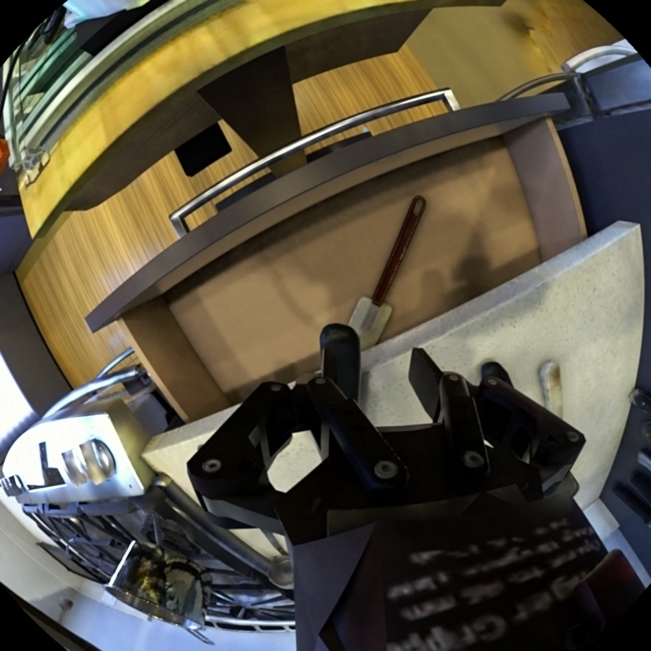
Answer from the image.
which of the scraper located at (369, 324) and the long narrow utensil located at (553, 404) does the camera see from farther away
Between the scraper located at (369, 324) and the long narrow utensil located at (553, 404), the more distant from the lens is the scraper.
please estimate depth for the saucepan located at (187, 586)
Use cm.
From the lens, the saucepan located at (187, 586) is about 24.6 cm away.
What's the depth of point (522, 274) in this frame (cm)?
The camera depth at point (522, 274) is 24.1 cm.
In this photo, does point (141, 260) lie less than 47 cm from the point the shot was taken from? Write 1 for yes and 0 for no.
0
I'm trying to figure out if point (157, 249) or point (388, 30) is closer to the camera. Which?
Looking at point (157, 249) and point (388, 30), the camera sits closer to point (388, 30).
